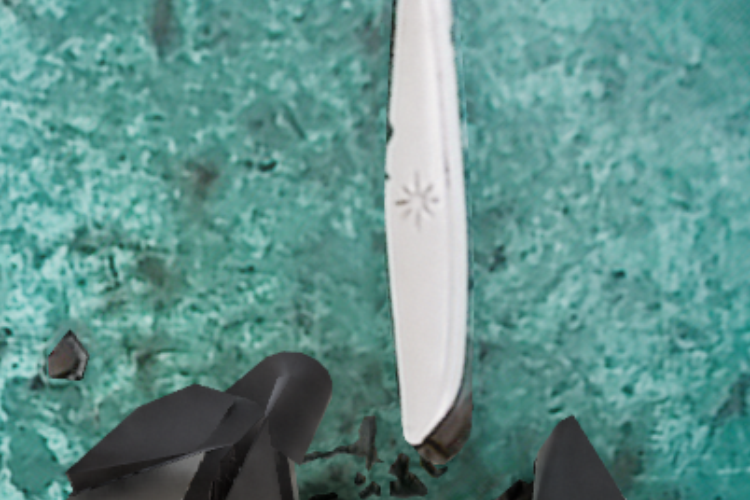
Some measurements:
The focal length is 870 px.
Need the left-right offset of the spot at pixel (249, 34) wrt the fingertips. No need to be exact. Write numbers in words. Three centimetres left
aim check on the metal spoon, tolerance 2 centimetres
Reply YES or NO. NO
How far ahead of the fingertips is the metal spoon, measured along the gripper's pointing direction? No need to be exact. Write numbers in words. Five centimetres
